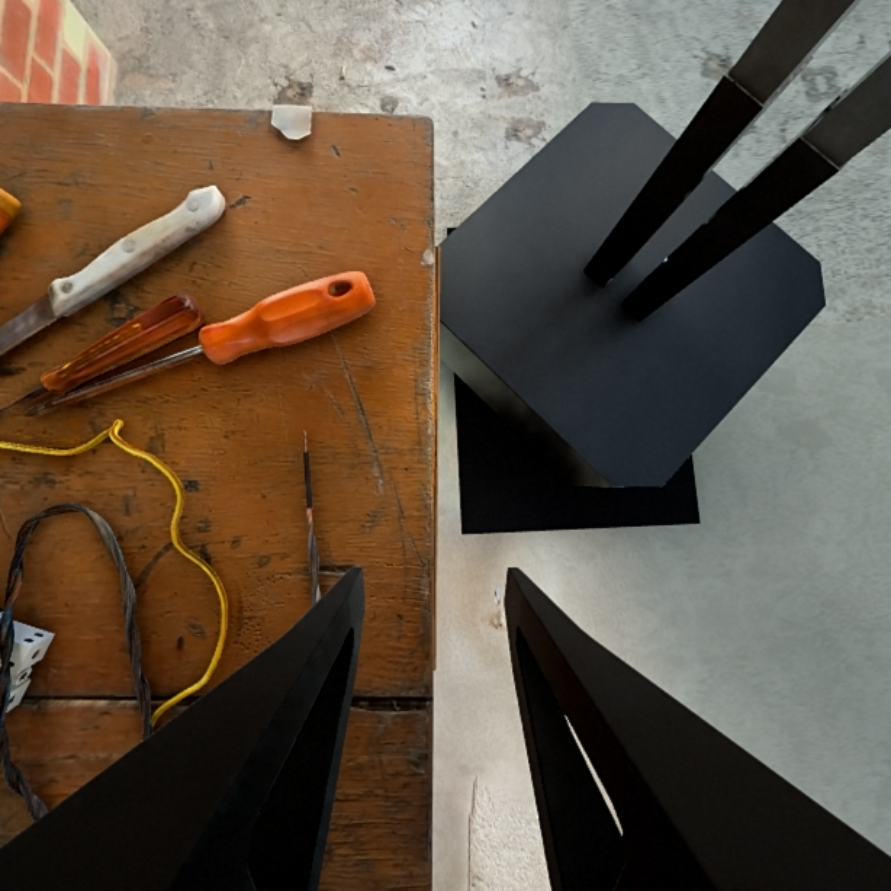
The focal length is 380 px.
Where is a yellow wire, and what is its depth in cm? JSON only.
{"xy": [154, 717], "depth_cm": 19.1}
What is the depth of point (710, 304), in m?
0.712
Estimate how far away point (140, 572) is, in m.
0.202
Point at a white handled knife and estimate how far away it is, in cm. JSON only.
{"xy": [95, 282], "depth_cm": 21.1}
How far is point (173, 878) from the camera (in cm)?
3.2
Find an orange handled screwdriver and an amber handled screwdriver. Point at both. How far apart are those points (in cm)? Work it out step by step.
Orange handled screwdriver: at (237, 334), depth ~ 19.8 cm
Amber handled screwdriver: at (103, 353), depth ~ 20.0 cm
Offset in the image plane ~ 7.3 cm
Depth offset = 20.0 - 19.8 = 0.2 cm
Distance = sqrt(offset in the image plane**2 + depth offset**2) = sqrt(7.3**2 + 0.2**2) = 7.3 cm
